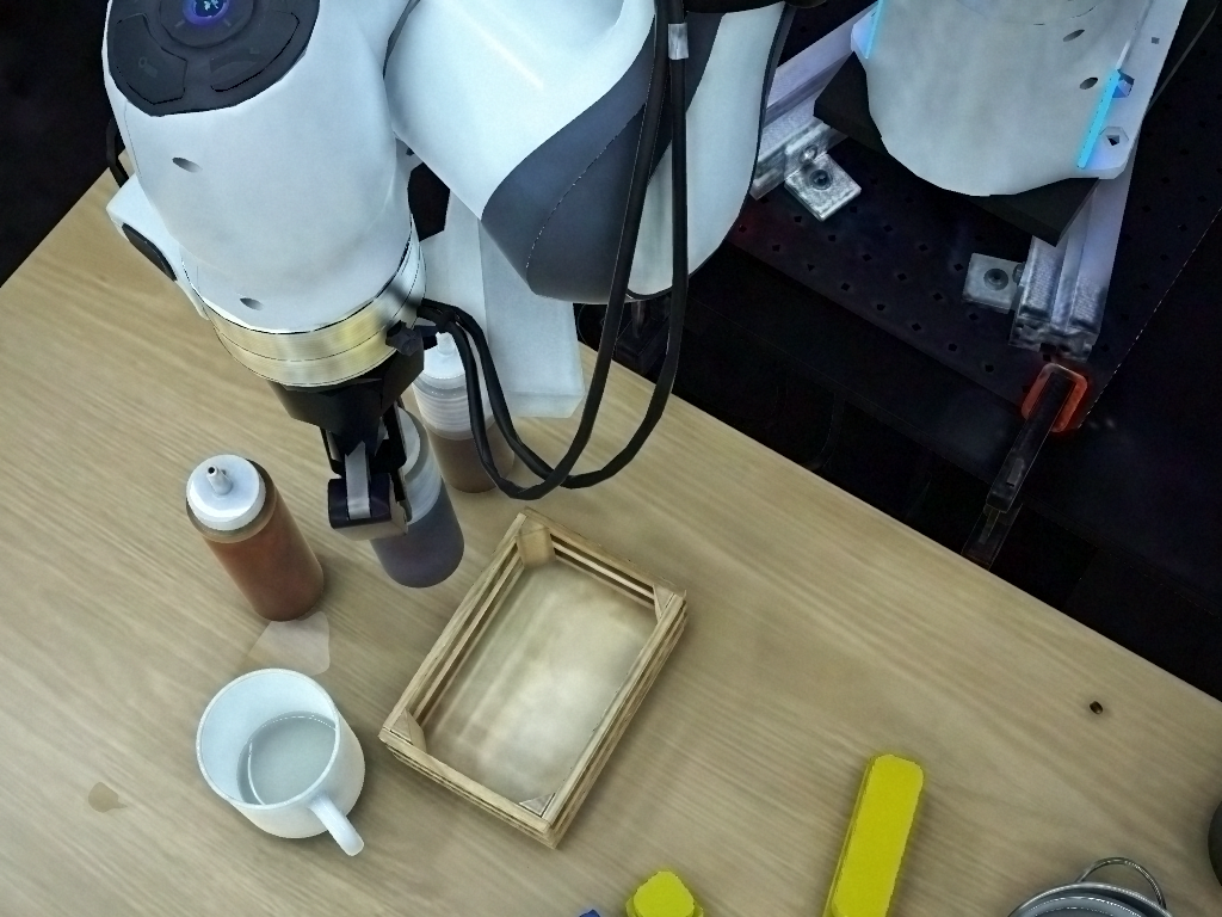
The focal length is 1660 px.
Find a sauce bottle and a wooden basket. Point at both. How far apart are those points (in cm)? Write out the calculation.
Sauce bottle: pixel (285, 566), depth ≈ 95.0 cm
Wooden basket: pixel (548, 726), depth ≈ 97.8 cm
Gap in the image plane ≈ 17.8 cm
Depth gap = 97.8 - 95.0 = 2.8 cm
Straight-line distance = √(gap in the image plane² + depth gap²) = √(17.8² + 2.8²) = 18.0 cm
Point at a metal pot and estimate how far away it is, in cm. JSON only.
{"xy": [1135, 899], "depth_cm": 87.6}
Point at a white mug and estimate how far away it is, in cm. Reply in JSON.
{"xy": [263, 736], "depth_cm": 96.9}
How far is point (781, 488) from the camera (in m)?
1.039
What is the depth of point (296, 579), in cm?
97.3
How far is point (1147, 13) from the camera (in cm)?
102.6
